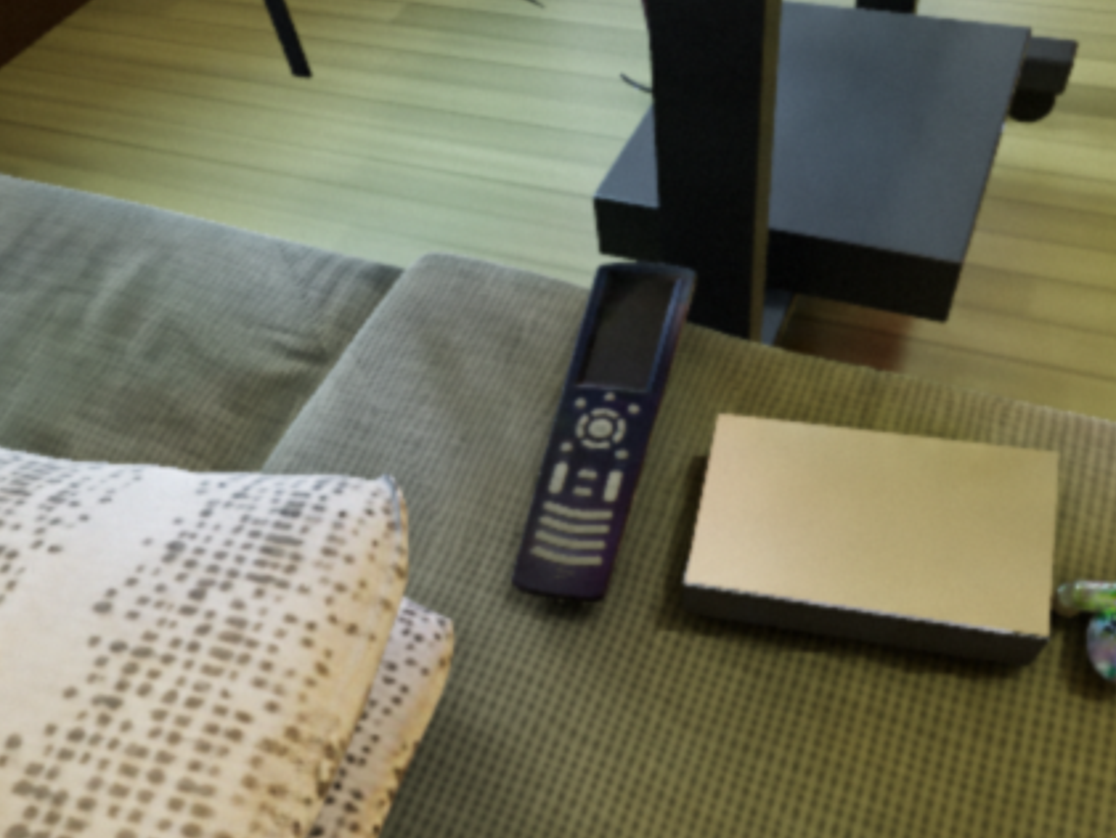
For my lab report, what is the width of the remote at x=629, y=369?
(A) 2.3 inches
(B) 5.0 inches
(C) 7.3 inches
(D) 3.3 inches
(A) 2.3 inches
